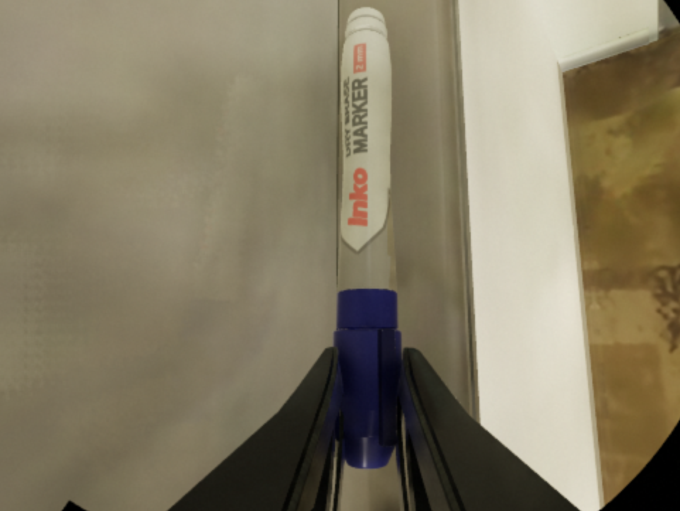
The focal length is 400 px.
**Question:** Which has more distance from the camera: the point at (382, 106) or the point at (429, 460)?
**Answer:** The point at (382, 106).

**Question:** Which has more distance from the camera: the point at (441, 506) or the point at (369, 31)?
**Answer:** The point at (369, 31).

**Question:** Which has more distance from the camera: the point at (369, 336) or the point at (323, 398)?
**Answer:** The point at (369, 336).

**Question:** What's the z-distance of the marker located at (361, 184) from the camera?
**Answer:** ~114 millimeters.

